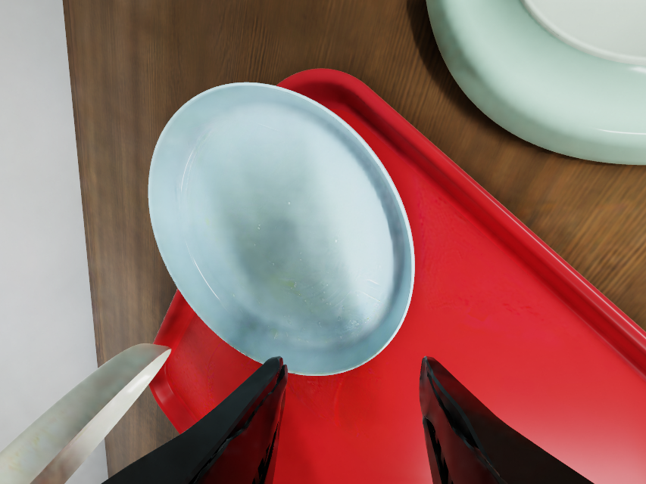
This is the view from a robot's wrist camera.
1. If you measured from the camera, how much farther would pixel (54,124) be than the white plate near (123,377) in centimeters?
Pixel (54,124) sits 13.3 cm further back.
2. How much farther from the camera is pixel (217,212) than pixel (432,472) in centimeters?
Looks like 14.2 cm.
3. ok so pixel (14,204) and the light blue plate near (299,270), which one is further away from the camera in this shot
Pixel (14,204) sits farther back.
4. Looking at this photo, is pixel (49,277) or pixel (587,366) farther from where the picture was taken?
Pixel (49,277) is deeper.
